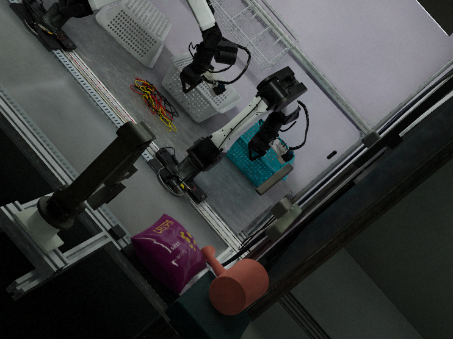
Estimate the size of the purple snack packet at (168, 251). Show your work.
Physical size ≈ 16.1 cm
Opposite edges: (147, 228), (193, 277)
Apparent size = √((193 - 147)² + (277 - 228)²) = 67 px
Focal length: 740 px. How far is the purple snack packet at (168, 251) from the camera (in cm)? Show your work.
Depth = focal length · physical size / apparent size = 740 · 16.1 / 67 = 177.8 cm
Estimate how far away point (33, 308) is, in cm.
254.7
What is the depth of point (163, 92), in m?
2.620
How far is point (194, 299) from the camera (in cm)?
172.8
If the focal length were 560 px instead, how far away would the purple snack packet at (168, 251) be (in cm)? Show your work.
Depth = focal length · physical size / apparent size = 560 · 16.1 / 67 = 134.6 cm
